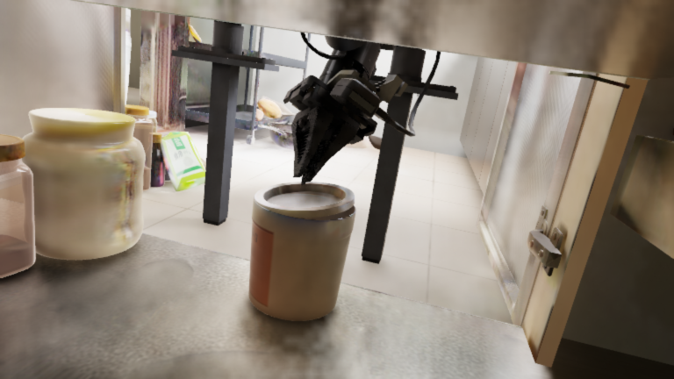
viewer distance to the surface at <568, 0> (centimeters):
13.8
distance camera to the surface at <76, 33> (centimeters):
84.1
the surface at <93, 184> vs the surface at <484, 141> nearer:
surface at <93, 184>
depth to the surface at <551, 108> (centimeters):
58.5
